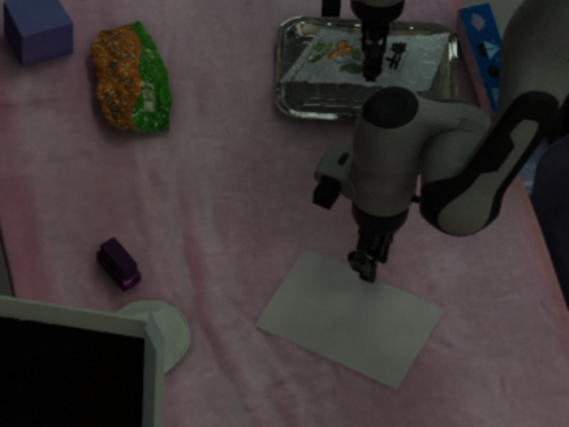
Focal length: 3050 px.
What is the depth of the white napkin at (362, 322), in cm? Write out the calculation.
True size ≈ 21.0 cm
Edge pixels: (280, 285), (420, 349)
Size in the image = √((420 − 280)² + (349 − 285)²) = 154 px
Distance from the camera = focal length × true size / size in the image = 3050 × 21.0 / 154 = 415.9 cm
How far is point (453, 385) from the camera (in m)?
4.047
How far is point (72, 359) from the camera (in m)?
3.164
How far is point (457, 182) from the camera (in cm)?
380.6
